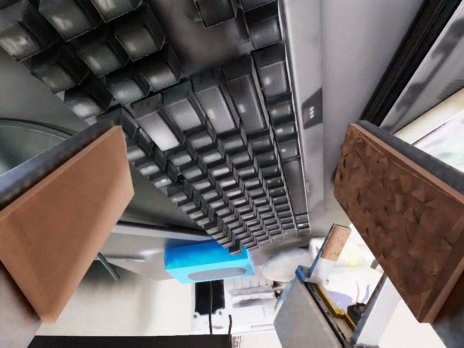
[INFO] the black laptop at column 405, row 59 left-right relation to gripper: right
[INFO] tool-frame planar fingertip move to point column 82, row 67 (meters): left 0.07, then up 0.02
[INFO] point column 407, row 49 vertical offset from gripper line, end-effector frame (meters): up 0.03
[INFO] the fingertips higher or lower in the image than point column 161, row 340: higher
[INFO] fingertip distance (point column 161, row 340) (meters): 0.38
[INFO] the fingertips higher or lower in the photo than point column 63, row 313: higher
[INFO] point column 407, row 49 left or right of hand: right
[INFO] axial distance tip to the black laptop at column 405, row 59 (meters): 0.10
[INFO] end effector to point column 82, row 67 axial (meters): 0.06
